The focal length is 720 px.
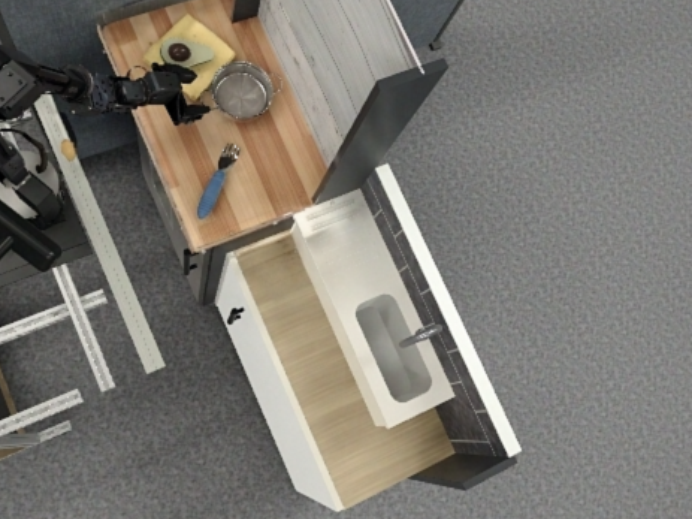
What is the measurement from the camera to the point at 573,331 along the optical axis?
6.181ft

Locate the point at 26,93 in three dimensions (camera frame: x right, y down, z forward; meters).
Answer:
(-0.316, -0.164, 0.714)

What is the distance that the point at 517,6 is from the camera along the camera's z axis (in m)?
2.078

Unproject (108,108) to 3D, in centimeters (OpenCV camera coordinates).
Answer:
(-32.1, -20.4, 97.9)

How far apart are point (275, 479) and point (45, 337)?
0.605 meters

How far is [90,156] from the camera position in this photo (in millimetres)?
1715

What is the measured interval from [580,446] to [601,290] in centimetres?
41.1

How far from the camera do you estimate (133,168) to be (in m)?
1.731

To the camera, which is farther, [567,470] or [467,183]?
[467,183]

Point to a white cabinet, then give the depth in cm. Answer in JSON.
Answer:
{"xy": [248, 316], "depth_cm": 127.4}

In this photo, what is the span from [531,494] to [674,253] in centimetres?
78.1

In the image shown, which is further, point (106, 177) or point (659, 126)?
point (659, 126)

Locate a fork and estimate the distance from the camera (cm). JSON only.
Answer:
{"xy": [217, 180], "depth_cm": 113.0}

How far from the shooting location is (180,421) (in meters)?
1.622

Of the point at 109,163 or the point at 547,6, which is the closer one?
the point at 109,163

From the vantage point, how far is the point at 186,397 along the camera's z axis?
5.369ft

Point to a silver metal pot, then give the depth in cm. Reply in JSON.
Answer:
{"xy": [236, 91], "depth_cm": 118.5}

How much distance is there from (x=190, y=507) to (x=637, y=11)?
1.852m

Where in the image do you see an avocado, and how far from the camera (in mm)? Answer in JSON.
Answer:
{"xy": [187, 51], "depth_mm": 1138}

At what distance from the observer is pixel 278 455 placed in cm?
165.2

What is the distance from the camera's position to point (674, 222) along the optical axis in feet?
6.652
